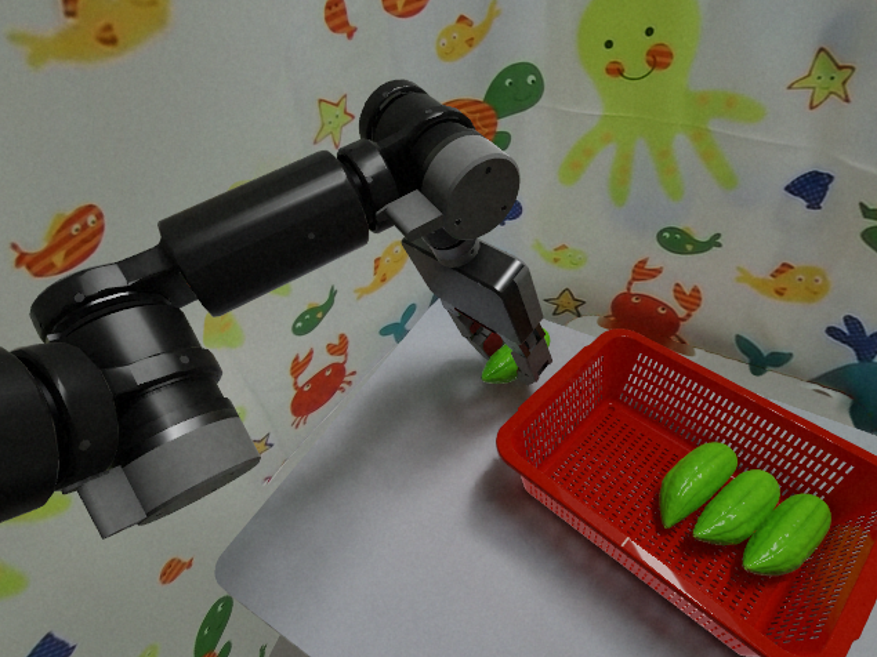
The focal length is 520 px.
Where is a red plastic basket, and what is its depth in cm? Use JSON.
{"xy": [653, 457], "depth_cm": 66.3}
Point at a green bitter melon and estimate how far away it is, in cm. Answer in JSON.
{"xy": [707, 460], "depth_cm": 60.1}
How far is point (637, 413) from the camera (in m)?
0.705
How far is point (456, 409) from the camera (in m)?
0.740
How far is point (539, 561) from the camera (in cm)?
58.9
